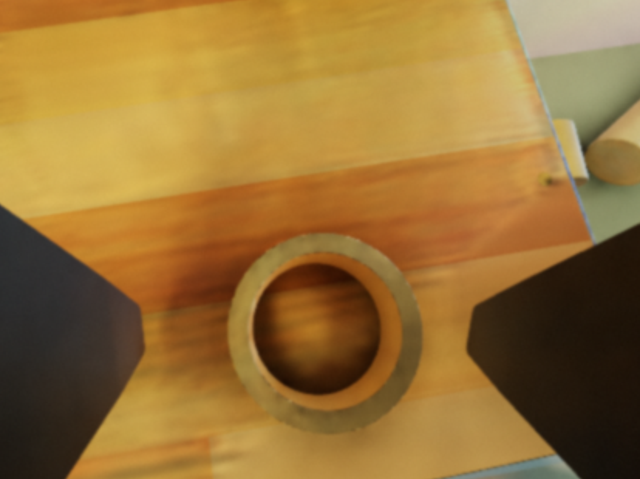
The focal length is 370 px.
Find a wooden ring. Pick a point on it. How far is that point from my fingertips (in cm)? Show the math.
Where the fingertips would meet: at (306, 327), depth ~ 8.1 cm
Wooden ring: at (364, 263), depth ~ 8.0 cm
Ahead = object depth - fingertip depth = 8.0 - 8.1 = -0.1 cm
Right of the fingertips ~ 1.2 cm
Down from the fingertips ~ -1.4 cm
Total distance = sqrt(ahead**2 + right**2 + down**2) = sqrt((-0.1)**2 + 1.2**2 + (-1.4)**2) = 1.8 cm
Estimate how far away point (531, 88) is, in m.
0.11
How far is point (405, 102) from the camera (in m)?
0.11
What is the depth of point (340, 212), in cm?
9.9
